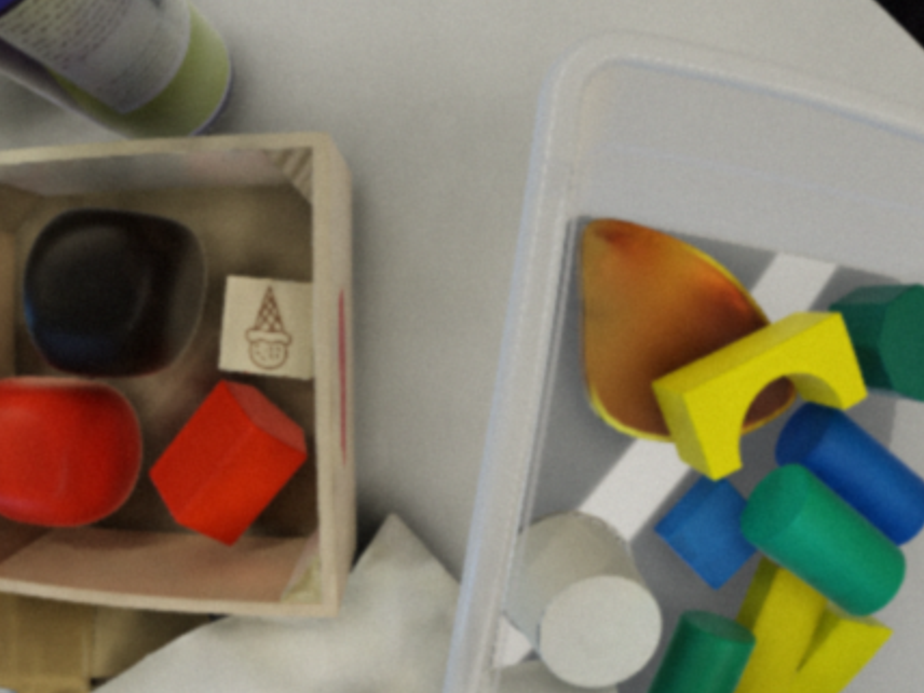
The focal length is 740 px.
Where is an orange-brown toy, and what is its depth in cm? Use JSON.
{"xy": [668, 318], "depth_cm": 23.4}
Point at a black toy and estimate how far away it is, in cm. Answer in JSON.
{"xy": [141, 294], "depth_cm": 19.4}
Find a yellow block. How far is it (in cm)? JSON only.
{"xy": [694, 404], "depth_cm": 20.5}
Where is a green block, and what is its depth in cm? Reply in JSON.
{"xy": [832, 553], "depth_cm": 20.5}
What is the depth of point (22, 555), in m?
0.208
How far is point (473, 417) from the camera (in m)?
0.248
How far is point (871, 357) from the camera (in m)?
0.213
